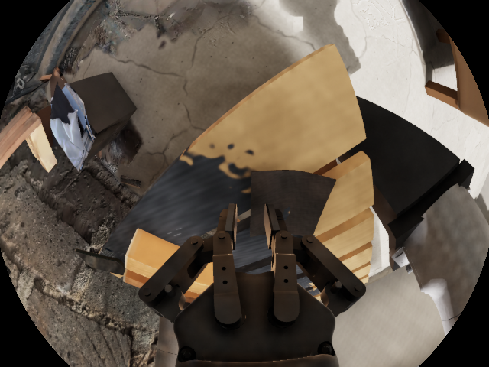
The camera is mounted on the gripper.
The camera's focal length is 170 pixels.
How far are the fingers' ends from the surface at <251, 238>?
Close to 7.0 cm.

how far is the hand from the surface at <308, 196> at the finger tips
Something like 6.1 cm.

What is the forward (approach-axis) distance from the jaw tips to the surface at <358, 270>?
Approximately 6.2 cm.

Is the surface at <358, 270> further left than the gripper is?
Nope.

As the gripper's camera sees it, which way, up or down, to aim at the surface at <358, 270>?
That's a move down.

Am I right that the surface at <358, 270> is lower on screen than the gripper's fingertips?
Yep.

